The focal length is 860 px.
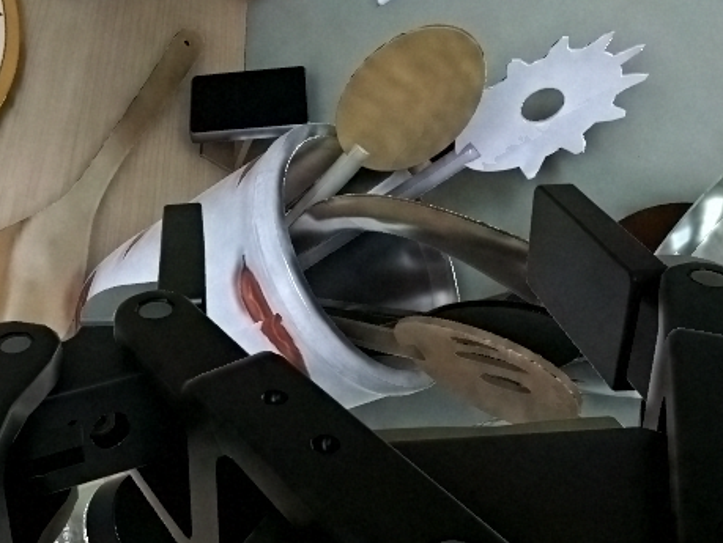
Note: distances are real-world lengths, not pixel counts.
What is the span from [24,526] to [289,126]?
0.53 metres

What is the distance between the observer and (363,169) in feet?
1.53

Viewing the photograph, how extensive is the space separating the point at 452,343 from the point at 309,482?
0.892 feet

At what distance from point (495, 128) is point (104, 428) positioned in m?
0.36

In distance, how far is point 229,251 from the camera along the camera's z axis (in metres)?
0.41

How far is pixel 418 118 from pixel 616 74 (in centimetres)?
9.6

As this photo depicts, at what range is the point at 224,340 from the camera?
11.1cm

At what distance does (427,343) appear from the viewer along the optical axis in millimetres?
366

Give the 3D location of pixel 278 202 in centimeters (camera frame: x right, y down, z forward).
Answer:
(-3.8, -3.2, 39.5)

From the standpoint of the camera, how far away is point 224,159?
0.65m

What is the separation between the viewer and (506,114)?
442 millimetres

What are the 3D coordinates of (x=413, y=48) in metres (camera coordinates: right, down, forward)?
(0.022, -0.098, 0.378)

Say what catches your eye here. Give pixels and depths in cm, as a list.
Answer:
- wooden spatula [19, 262]: 47.3 cm
- small black timer [273, 93]: 63.8 cm
- wooden spoon [411, 123]: 40.2 cm
- white pasta server [588, 99]: 42.9 cm

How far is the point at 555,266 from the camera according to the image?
166 millimetres

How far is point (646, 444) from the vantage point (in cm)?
10.4
